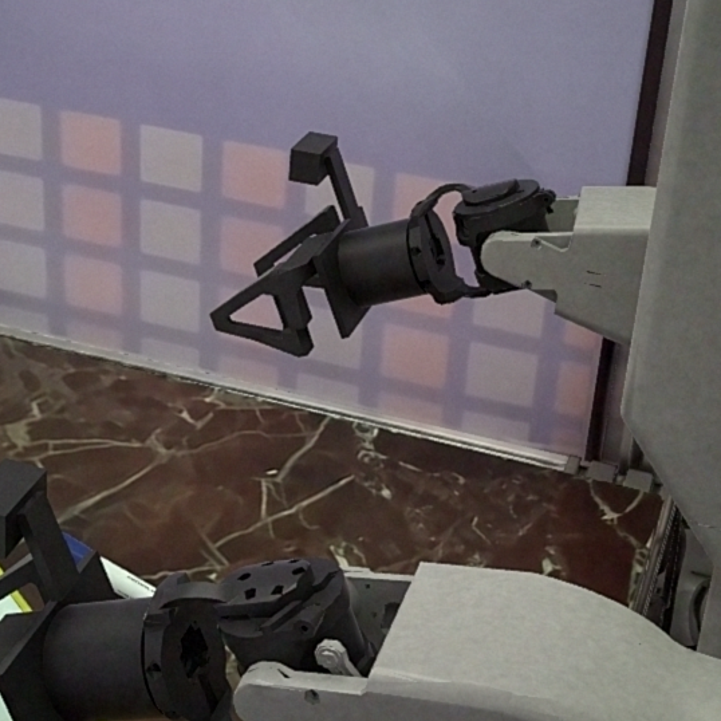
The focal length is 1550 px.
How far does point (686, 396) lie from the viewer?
76.0 centimetres

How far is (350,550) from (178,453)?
177 mm

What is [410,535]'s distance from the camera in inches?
44.79

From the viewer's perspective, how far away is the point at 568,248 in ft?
3.40

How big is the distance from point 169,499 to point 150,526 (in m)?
0.04

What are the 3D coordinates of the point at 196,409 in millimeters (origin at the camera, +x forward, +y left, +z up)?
(1272, 135, -40)

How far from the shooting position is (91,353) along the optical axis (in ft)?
4.53

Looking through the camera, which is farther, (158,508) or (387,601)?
(158,508)

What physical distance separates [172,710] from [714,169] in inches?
13.75

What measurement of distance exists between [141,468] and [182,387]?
0.13 metres

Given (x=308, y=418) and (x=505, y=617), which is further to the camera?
(x=308, y=418)

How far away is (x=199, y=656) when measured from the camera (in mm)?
739

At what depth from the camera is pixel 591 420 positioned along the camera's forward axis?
1300mm

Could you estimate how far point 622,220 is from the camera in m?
1.03

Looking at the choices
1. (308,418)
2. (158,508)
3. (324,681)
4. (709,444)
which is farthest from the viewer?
(308,418)

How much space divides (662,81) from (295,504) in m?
0.41

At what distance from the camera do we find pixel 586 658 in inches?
25.69

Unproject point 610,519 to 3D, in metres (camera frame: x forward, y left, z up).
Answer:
(1.172, -0.188, -0.119)

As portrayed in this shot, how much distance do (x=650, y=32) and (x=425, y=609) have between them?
0.60 m

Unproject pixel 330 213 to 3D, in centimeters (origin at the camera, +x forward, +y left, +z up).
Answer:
(118.3, 2.3, 11.2)

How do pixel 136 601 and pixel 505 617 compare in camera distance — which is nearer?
pixel 505 617

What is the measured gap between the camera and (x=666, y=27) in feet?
3.71

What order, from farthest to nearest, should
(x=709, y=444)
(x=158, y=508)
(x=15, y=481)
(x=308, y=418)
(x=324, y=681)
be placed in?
1. (x=308, y=418)
2. (x=158, y=508)
3. (x=709, y=444)
4. (x=15, y=481)
5. (x=324, y=681)
